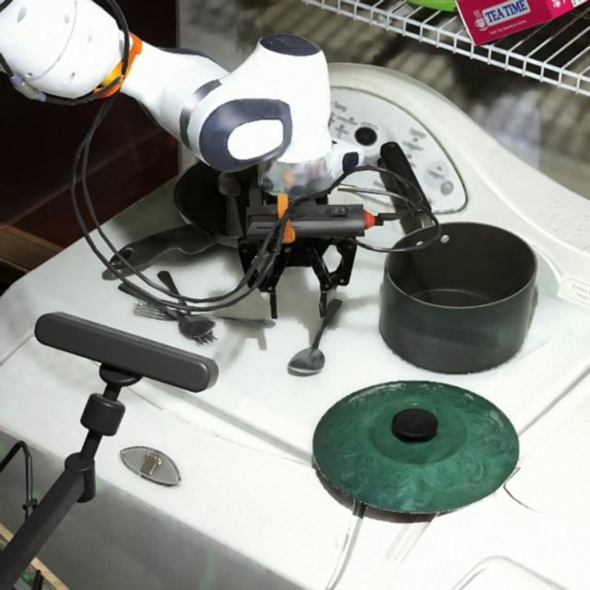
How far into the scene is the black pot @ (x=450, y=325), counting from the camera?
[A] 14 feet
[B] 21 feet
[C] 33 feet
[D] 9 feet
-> [D]
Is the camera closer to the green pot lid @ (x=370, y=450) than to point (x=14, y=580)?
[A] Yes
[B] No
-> [B]
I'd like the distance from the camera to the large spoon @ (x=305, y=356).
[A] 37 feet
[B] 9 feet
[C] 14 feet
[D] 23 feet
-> [B]
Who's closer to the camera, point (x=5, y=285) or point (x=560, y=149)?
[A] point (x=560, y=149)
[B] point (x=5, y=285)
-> [A]
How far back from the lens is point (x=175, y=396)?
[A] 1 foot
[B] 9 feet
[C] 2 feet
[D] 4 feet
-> [B]
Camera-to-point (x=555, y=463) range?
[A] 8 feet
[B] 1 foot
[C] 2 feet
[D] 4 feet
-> [A]
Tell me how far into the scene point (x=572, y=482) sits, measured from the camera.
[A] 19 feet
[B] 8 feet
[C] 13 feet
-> [B]
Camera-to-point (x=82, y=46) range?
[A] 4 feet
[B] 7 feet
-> [B]
